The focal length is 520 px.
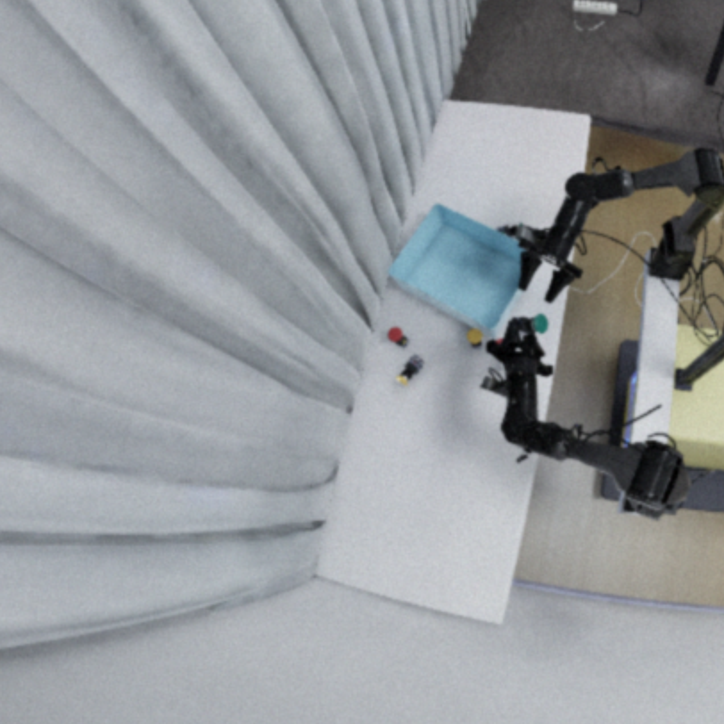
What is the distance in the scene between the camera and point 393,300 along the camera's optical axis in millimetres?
1377

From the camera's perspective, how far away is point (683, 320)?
178.4 cm

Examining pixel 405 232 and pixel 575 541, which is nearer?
pixel 405 232

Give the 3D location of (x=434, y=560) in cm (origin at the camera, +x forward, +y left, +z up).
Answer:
(117.3, -15.8, -47.8)

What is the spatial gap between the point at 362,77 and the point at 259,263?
435mm

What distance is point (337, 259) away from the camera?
38.68 inches

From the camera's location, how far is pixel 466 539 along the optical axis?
116.3 centimetres

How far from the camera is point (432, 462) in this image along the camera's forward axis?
48.62 inches

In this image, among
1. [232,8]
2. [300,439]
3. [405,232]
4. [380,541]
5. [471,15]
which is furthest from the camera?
[471,15]

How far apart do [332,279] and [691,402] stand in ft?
2.927

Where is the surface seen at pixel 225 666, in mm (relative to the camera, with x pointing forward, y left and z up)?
(619, 205, -413)

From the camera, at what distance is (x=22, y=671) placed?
0.411 m

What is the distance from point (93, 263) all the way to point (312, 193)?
1.255ft

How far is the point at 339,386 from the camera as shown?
113.7 cm

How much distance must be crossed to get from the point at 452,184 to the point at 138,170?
1.064 m

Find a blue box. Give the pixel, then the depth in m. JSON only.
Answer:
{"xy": [469, 279], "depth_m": 1.322}

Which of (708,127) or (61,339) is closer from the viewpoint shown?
(61,339)

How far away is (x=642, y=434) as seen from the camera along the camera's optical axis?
3.518ft
